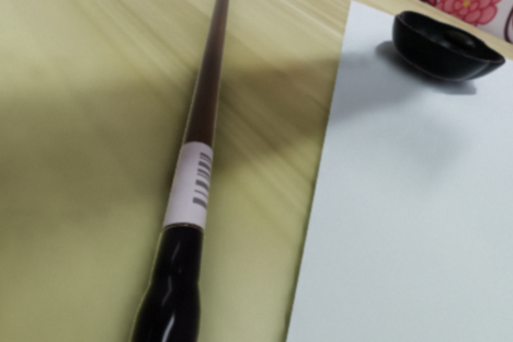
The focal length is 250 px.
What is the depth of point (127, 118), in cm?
7.5
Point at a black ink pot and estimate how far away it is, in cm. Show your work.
Location: (444, 61)
Edges: (391, 31), (494, 70)
Span in pixels = √((494 − 391)² + (70 − 31)²) = 110 px
Real span ≈ 6.2 cm
Depth = focal length × real span / span in pixels = 250 × 6.2 / 110 = 14.1 cm
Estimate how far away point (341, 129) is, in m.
0.094
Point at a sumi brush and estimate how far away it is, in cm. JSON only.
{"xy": [167, 292], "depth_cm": 4.0}
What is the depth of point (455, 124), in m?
0.123
